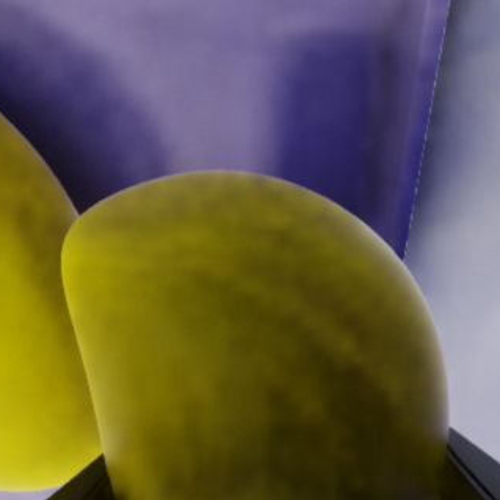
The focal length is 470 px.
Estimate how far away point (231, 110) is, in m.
0.11
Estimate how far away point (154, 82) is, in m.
0.11
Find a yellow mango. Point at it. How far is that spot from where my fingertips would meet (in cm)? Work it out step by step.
Where the fingertips would meet: pixel (280, 457), depth ≈ 9.7 cm
Yellow mango: pixel (207, 402), depth ≈ 5.4 cm
Forward = object depth − fingertip depth = 5.4 − 9.7 = -4.3 cm
Right of the fingertips ≈ -0.8 cm
Down from the fingertips ≈ -2.3 cm
Straight-line distance = √(forward² + right² + down²) = √((-4.3)² + (-0.8)² + (-2.3)²) = 4.9 cm
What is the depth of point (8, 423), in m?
0.10
